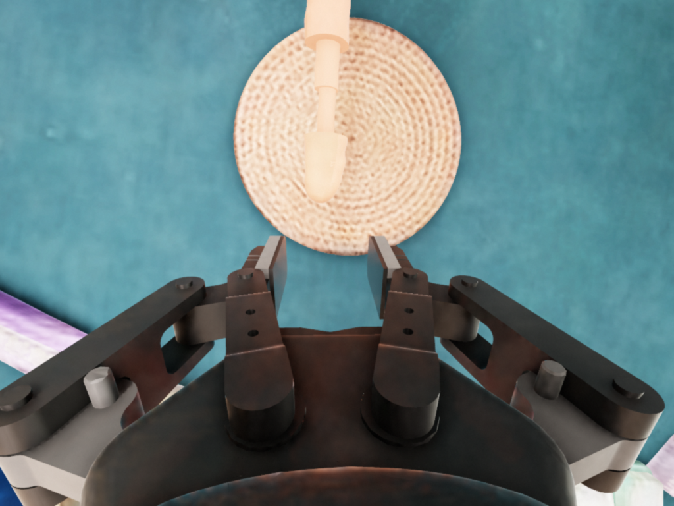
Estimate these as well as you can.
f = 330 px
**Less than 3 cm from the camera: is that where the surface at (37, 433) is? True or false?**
false

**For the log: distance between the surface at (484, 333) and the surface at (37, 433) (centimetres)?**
26.2

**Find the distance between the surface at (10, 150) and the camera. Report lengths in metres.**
0.234

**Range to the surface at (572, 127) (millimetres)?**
250

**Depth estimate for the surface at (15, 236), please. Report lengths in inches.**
9.4

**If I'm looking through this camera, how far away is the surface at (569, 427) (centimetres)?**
7.0

